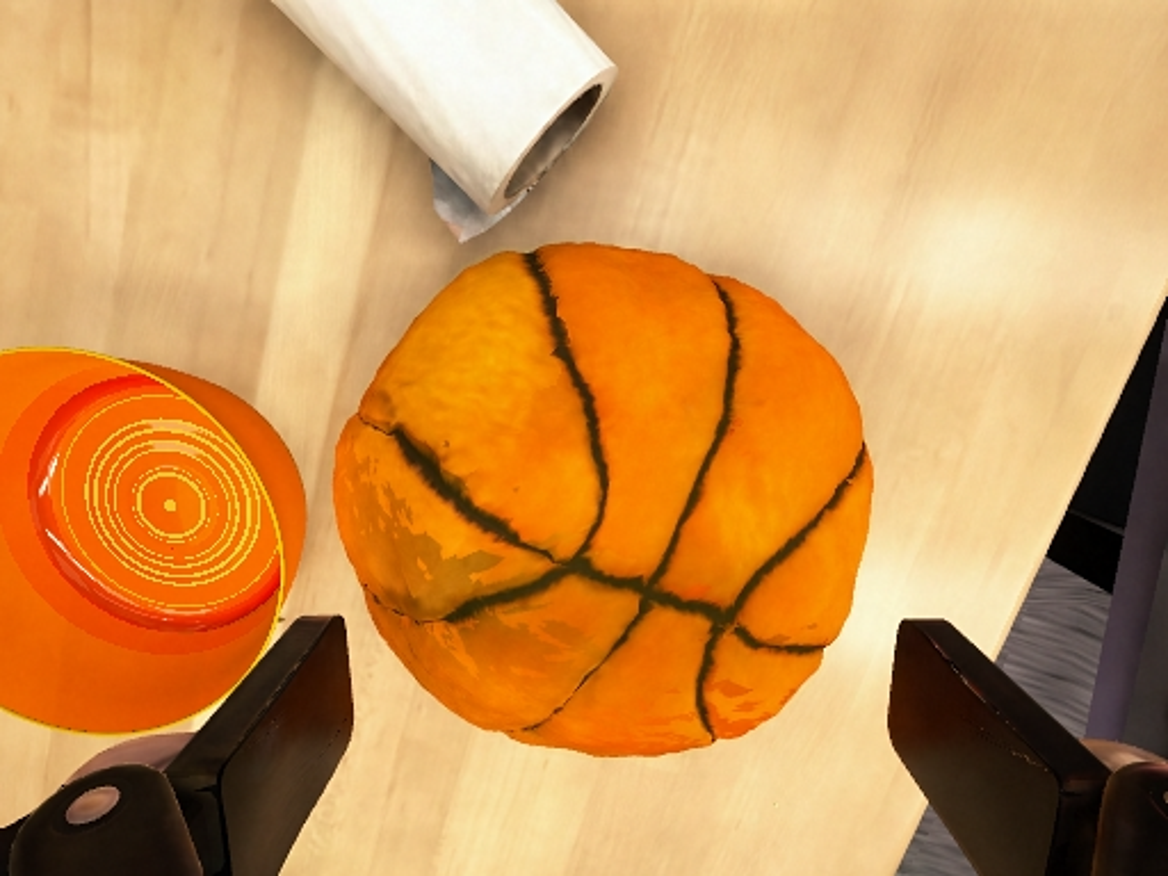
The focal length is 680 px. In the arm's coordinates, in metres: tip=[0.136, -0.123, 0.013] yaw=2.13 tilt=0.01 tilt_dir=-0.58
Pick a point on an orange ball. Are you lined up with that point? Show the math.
Orange ball: at (676, 573)
Where the gripper would land: (610, 587)
Offset right in the image ≈ 0.013 m
Offset up in the image ≈ 0.002 m
Image right, in the arm's axes = (cos(yaw), sin(yaw)) = (cos(2.13), sin(2.13)) = (-0.531, 0.848)
Image up, in the arm's axes = (-sin(yaw), cos(yaw)) = (-0.848, -0.531)
Move = offset right × image right + offset up × image up = 0.013 × (-0.531, 0.848) + 0.002 × (-0.848, -0.531) = (-0.009, 0.010) m
Goal = tip + move = (0.136, -0.123) + (-0.009, 0.010) = (0.127, -0.113) m
Length of the move = √((-0.009)² + 0.010²) = 0.013 m
Lined up (within 0.02 m)? 0.013 < 0.02, so yes
